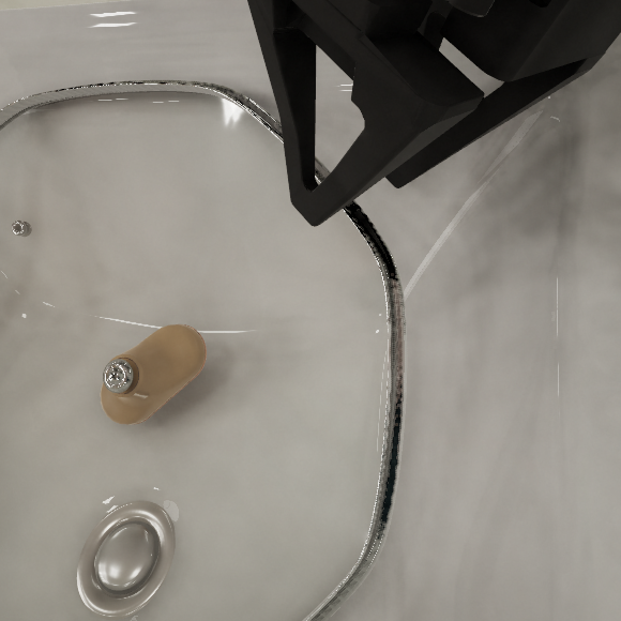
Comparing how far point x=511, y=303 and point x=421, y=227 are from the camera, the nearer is point x=511, y=303.
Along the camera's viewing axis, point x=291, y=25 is 10.9 centimeters out.
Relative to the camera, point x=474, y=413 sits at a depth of 16.8 centimeters.
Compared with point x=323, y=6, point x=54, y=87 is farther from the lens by 15.0 centimeters.
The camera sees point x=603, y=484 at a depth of 11.8 centimeters.
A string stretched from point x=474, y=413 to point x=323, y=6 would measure 14.7 centimeters.
